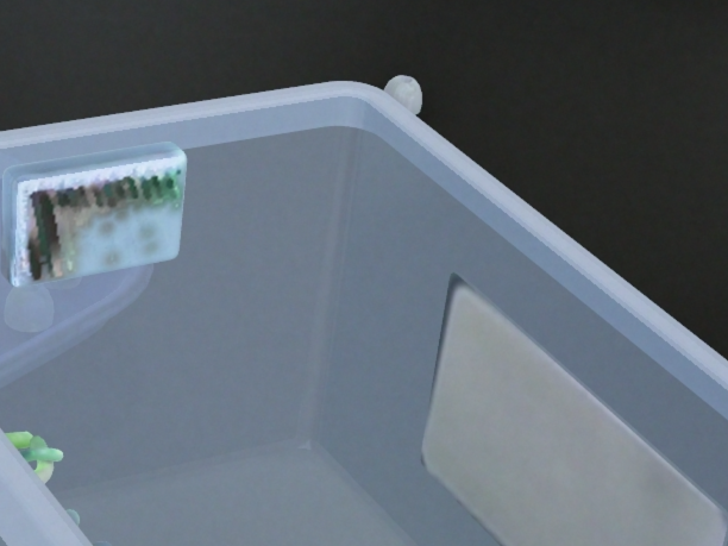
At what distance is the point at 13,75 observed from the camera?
0.628 metres

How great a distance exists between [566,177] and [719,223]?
0.040 meters

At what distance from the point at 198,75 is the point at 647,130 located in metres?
0.119

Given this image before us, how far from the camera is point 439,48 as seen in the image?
673mm

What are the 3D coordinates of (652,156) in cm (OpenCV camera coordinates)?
(7.4, -3.0, 62.7)

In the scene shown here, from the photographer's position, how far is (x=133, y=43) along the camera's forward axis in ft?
2.145

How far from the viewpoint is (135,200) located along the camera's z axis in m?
0.438

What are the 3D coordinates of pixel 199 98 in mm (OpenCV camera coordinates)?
(-42, -45, 628)

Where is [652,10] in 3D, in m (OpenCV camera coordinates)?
(0.084, -0.077, 0.714)

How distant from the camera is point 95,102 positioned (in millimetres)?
619

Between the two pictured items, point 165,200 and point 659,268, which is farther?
point 659,268

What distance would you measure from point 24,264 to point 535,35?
28.6 cm

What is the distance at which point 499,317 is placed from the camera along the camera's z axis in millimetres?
425

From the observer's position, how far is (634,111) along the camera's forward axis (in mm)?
650

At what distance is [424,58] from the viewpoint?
26.20 inches

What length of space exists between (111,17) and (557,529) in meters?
0.293

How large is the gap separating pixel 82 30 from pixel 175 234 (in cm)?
22.3

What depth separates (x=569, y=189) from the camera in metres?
0.605

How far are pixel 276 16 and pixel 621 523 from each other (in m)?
0.308
